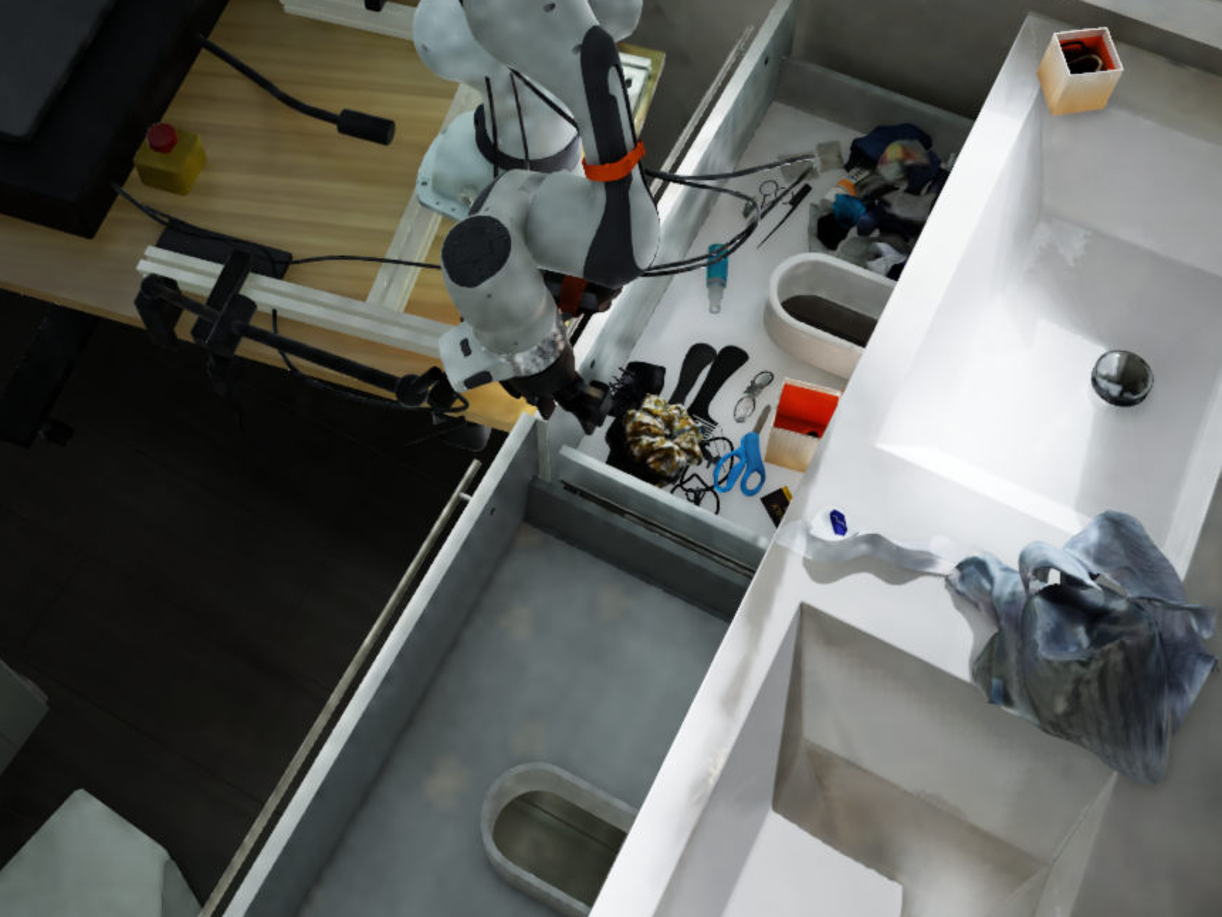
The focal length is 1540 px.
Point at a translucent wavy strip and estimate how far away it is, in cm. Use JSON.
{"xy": [815, 541], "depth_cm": 157.7}
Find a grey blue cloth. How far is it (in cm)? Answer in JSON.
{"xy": [1151, 640], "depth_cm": 136.8}
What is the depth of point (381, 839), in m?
1.702
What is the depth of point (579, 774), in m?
1.729
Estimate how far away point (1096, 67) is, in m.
1.858
